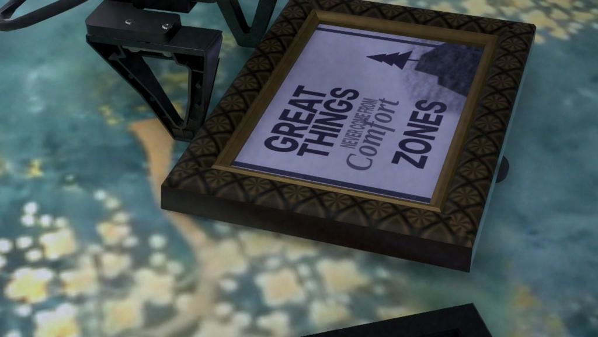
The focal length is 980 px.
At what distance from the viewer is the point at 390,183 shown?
499 millimetres

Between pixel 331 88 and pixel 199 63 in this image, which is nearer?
pixel 199 63

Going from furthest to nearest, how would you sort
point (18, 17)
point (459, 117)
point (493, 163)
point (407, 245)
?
point (459, 117) → point (493, 163) → point (407, 245) → point (18, 17)

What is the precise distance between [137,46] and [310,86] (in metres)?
0.122

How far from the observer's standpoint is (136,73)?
511 mm

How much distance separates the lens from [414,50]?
0.598 meters

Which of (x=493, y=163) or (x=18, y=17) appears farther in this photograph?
(x=493, y=163)

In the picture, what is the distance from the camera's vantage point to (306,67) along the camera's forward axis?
58.5 cm

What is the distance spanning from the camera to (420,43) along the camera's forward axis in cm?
60.4

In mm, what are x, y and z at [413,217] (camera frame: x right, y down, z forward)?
(55, 23, 469)

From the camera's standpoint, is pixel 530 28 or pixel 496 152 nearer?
pixel 496 152

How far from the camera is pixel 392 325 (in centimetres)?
43.5

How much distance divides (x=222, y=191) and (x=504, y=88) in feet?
0.576

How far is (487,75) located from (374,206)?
13.7cm

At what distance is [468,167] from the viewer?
0.497m

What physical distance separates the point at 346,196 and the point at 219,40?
0.327ft

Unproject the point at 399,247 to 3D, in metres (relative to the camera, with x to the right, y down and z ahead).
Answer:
(0.048, 0.038, 0.467)

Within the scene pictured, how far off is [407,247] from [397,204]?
0.024m

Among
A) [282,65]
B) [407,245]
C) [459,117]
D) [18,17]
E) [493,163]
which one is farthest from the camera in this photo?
[282,65]

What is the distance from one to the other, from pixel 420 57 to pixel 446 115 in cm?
6.1

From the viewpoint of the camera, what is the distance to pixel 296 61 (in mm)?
591

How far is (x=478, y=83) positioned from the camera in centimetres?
55.9

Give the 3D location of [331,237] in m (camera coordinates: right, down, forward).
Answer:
(0.016, 0.034, 0.476)
